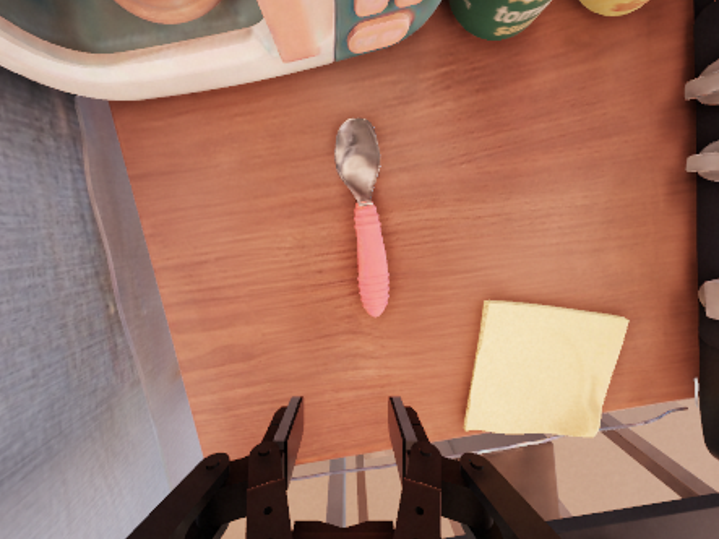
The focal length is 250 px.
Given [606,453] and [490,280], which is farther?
[606,453]

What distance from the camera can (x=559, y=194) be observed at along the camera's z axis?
0.600 ft

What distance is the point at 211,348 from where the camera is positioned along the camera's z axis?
7.40 inches

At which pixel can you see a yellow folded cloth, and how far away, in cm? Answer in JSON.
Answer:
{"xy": [562, 390], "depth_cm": 20.4}

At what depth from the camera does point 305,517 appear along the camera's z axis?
1.09 metres

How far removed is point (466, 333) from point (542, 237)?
0.295ft

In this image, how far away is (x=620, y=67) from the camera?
17.0 centimetres

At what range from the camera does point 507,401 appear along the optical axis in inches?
7.96

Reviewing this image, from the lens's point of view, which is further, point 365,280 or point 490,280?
point 490,280

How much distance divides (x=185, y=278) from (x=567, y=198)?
0.28 m

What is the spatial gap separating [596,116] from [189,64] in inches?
10.49

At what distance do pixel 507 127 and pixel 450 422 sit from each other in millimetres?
227

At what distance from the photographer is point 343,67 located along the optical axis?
0.16 m

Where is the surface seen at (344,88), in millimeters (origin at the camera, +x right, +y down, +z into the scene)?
(-12, -124, 160)

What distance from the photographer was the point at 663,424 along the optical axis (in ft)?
3.64

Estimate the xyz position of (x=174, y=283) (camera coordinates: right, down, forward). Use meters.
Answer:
(-0.139, 0.009, 0.177)

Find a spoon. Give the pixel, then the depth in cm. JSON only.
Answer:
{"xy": [361, 142], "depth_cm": 16.5}

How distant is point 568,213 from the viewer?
186 mm

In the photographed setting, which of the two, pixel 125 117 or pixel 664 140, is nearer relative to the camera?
pixel 125 117
